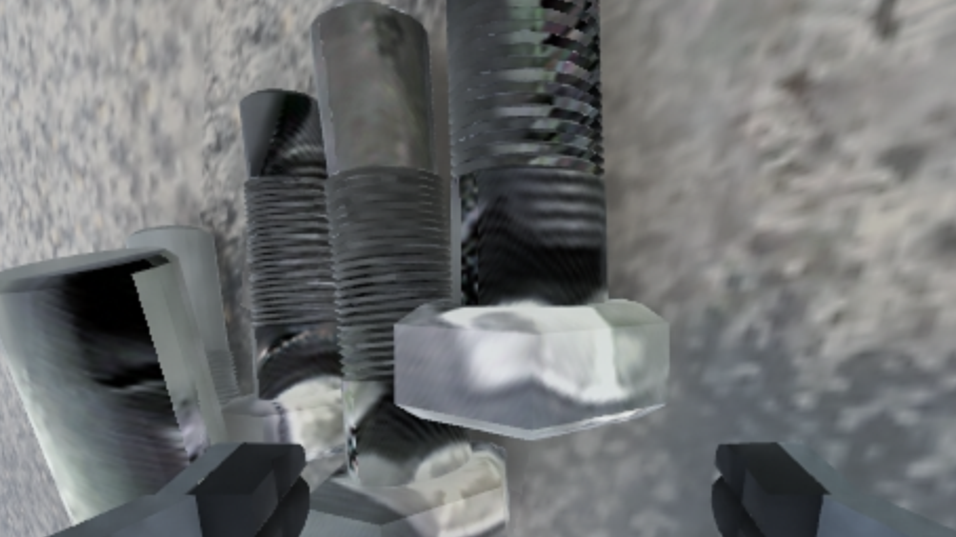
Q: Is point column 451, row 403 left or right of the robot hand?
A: left
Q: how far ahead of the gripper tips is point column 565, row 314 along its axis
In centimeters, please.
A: ~2.9 cm
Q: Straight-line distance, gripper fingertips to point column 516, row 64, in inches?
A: ~4.0 in
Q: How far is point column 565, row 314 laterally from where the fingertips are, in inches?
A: 0.5 in to the right
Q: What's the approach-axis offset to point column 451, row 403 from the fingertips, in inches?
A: ~1.0 in
